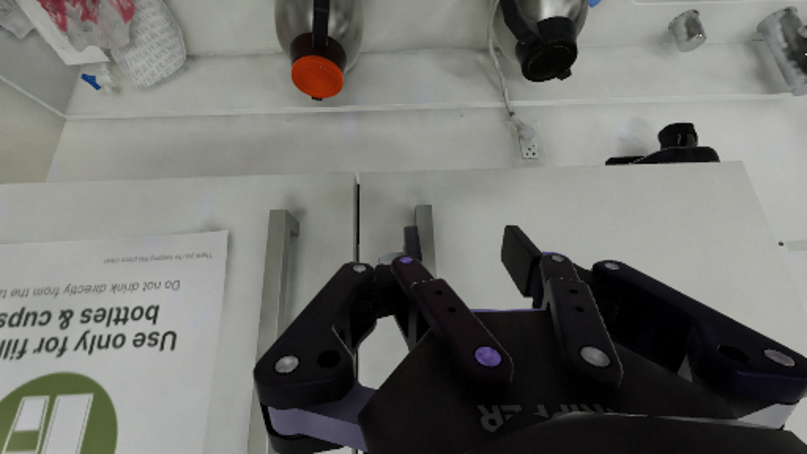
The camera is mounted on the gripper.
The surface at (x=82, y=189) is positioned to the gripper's left.
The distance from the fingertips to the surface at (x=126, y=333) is 251 millimetres.
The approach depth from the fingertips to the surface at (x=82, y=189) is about 102 millimetres.
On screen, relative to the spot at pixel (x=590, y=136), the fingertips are lower.
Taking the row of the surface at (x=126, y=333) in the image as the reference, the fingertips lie above it.
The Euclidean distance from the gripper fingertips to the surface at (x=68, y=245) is 308 millimetres.
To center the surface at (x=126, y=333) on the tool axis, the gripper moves 234 millimetres to the left and 87 millimetres down.
